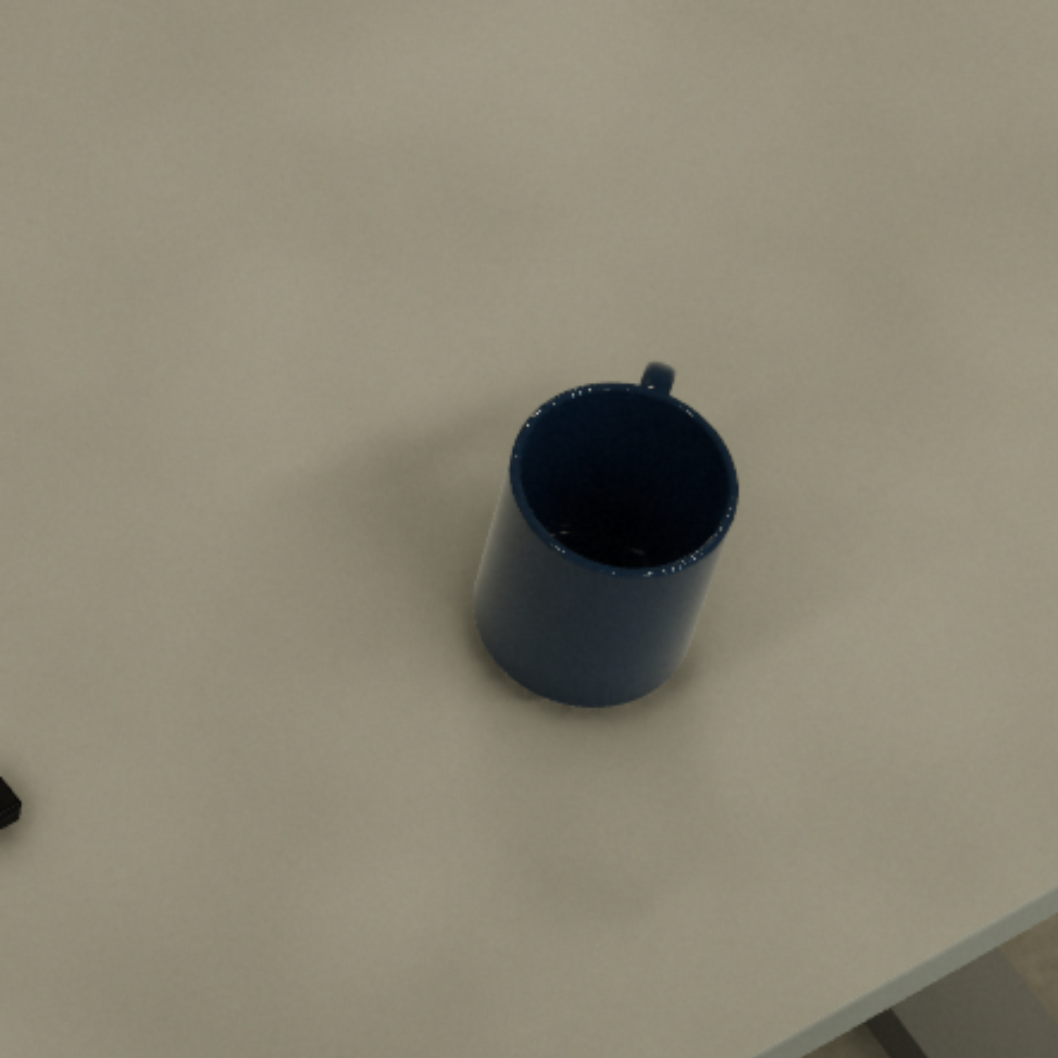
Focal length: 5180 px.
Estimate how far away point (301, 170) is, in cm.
194.2
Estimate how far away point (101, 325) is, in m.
1.888
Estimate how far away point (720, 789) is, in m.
1.834
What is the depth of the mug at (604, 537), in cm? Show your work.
Physical span ≈ 12.5 cm
Endpoints: (550, 700), (663, 362)
Span in pixels = √((663 − 550)² + (700 − 362)²) = 356 px
Distance from the camera = focal length × physical span / span in pixels = 5180 × 12.5 / 356 = 181.9 cm
